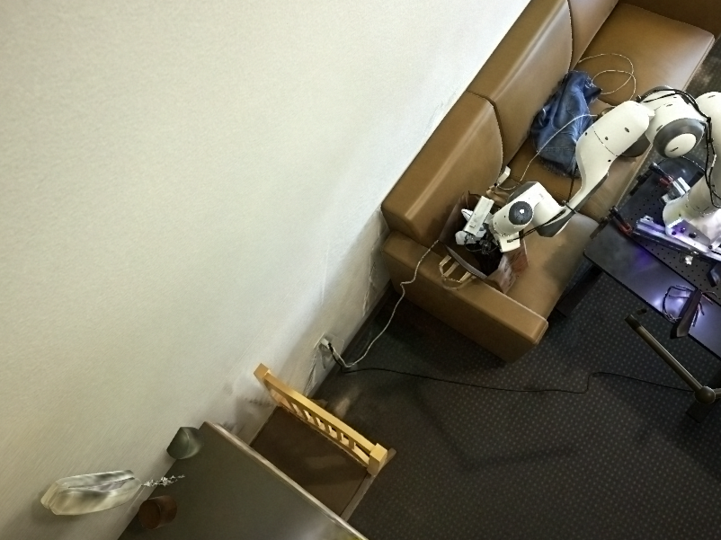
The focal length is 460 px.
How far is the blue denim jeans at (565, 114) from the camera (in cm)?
197.0
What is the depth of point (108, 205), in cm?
71.3
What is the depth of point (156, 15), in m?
0.618
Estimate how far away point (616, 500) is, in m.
2.152
